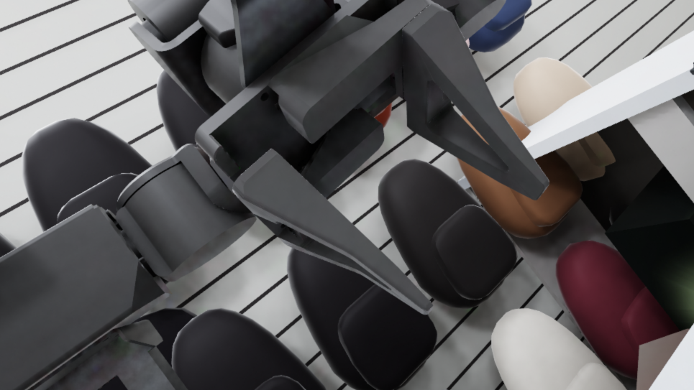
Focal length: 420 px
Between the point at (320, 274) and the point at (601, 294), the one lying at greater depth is the point at (601, 294).
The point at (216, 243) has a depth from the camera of 0.47 m.
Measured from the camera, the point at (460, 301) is 1.23 m away.
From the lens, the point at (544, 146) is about 1.16 m away.
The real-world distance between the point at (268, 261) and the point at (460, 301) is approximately 0.59 m.
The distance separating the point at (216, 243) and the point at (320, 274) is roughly 0.65 m.
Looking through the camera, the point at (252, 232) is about 1.30 m away.
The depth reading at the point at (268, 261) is 1.29 m.
